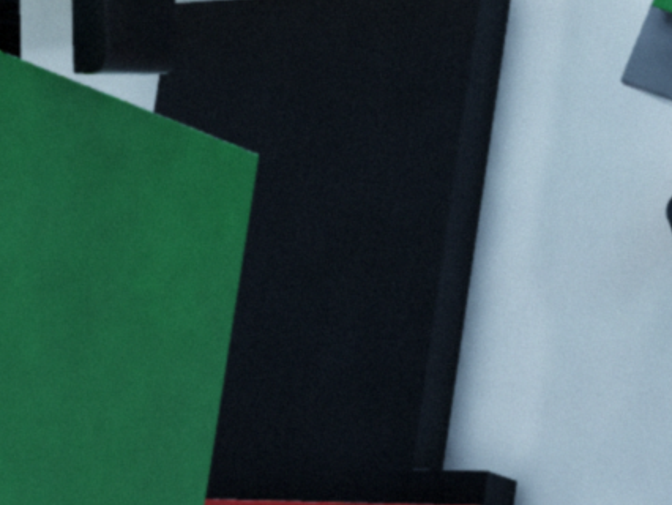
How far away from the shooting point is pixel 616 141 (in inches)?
36.97

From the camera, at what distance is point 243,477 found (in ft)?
3.177

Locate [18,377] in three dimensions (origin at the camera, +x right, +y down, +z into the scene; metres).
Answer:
(-0.055, 0.022, 0.789)

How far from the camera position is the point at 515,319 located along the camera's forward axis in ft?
3.099

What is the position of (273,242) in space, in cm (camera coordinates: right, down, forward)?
(-1.3, -0.2, 98.0)

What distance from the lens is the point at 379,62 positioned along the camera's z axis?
38.30 inches

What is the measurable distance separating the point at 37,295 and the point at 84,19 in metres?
0.051

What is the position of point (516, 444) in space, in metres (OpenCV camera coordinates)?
(0.037, 0.039, 0.936)

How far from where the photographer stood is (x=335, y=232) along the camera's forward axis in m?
0.969

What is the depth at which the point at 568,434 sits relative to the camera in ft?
3.045

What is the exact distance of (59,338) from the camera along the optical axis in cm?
79.7

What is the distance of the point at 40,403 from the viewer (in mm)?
793

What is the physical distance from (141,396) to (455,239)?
0.153 meters

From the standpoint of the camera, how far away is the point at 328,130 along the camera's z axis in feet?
3.207

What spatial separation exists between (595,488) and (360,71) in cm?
11.2

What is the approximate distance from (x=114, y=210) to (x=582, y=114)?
0.167m
